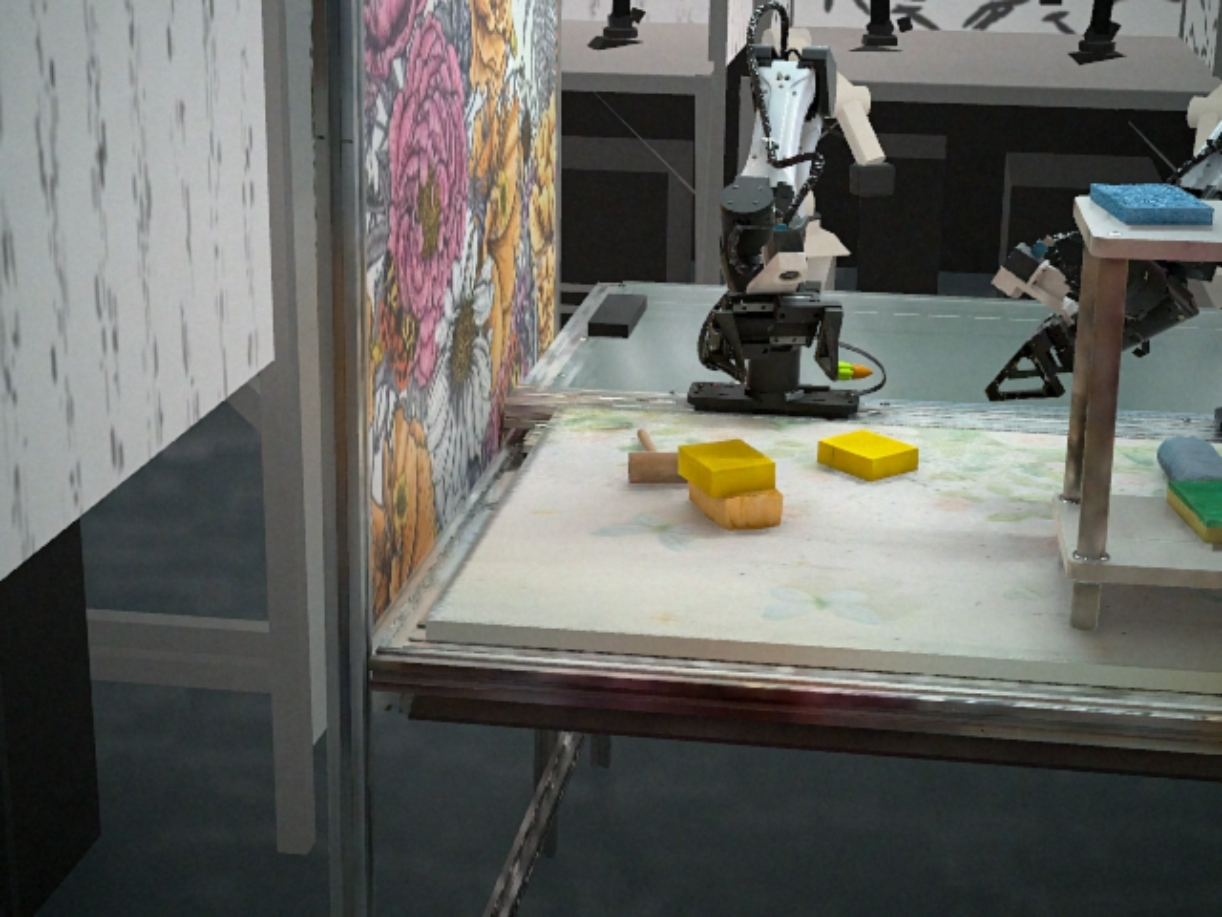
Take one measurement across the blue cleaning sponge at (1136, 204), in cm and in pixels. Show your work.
Real size ≈ 9.6 cm
Opposite edges: (1095, 204), (1204, 204)
Apparent size = 1204 − 1095 = 109 px
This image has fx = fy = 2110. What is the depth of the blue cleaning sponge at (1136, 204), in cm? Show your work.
Depth = focal length × real size / apparent size = 2110 × 9.6 / 109 = 185.8 cm
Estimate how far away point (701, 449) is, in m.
2.12
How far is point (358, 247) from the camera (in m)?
1.69
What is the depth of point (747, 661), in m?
1.80
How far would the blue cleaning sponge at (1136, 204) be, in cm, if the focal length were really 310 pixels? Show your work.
Depth = focal length × real size / apparent size = 310 × 9.6 / 109 = 27.3 cm
